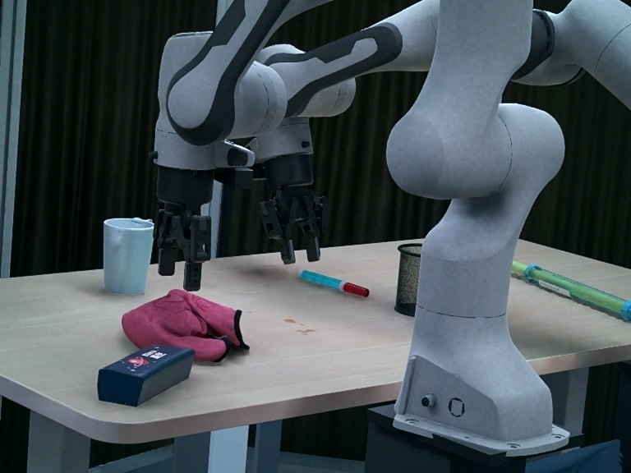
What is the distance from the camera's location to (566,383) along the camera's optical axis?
3.284 m

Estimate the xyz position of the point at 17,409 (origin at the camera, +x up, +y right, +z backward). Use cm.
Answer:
(-30.7, -52.8, -342.4)

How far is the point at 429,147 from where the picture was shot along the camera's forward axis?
2.206 metres

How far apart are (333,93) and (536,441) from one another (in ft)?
2.965

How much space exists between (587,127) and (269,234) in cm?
82.1

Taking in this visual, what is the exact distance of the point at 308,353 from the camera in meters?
2.647

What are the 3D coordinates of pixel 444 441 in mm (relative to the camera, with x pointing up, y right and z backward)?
(-241, 151, -2269)

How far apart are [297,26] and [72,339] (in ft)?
3.829

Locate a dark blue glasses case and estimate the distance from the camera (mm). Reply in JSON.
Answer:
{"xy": [158, 360], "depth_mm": 2391}

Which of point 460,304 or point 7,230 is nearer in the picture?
point 460,304

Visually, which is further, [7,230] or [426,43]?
[7,230]

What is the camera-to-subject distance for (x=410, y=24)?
9.475 ft

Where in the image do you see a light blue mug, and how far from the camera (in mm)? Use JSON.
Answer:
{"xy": [126, 279], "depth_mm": 2886}

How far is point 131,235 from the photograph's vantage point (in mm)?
2868

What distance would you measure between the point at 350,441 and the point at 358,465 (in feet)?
0.188

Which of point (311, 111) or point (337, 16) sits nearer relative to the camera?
point (311, 111)

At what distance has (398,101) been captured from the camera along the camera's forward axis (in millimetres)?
3643

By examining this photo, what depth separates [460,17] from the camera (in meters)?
2.243

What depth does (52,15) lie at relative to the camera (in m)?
3.306
